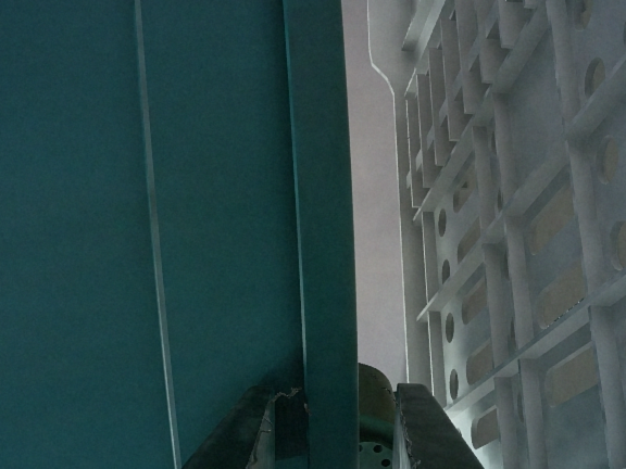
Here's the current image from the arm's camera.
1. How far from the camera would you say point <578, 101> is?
19.3 cm
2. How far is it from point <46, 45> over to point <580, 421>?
14.0 cm
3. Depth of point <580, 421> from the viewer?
18.6 cm
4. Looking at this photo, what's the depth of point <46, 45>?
9.2 cm
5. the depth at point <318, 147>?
8.8 cm
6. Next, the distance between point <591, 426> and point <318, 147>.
11.9 cm
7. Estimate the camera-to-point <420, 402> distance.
9.0 cm
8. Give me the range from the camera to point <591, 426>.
18.1 cm
